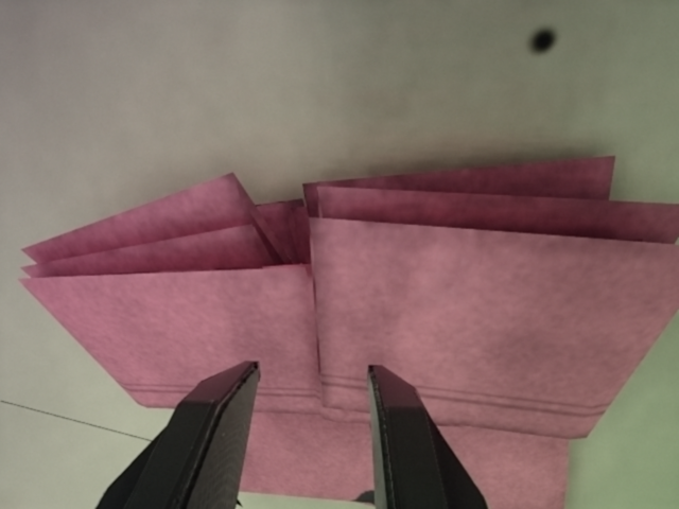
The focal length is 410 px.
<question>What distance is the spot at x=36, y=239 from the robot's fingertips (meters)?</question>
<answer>0.152 meters.</answer>
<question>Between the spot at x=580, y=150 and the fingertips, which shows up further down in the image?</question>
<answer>In the image, the fingertips appear further down.</answer>
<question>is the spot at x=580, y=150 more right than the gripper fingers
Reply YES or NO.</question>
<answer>YES</answer>
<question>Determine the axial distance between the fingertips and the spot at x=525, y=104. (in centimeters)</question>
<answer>The spot at x=525, y=104: 3.8 centimeters.</answer>
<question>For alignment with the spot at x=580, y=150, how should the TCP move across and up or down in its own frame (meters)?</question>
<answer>The alignment correction needed for the spot at x=580, y=150 in the gripper's own frame is 0.077 meters right and 0.051 meters up.</answer>
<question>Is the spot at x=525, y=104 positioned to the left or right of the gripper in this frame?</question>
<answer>Right, as far as I can tell.</answer>
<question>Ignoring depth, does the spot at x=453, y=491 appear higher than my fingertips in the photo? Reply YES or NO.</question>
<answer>NO.</answer>
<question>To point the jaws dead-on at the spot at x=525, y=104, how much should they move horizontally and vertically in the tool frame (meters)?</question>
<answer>It's 0.060 meters right and 0.063 meters up in the gripper's frame.</answer>
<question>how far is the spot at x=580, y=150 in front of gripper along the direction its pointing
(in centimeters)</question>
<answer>That'd be 3.6 centimeters.</answer>
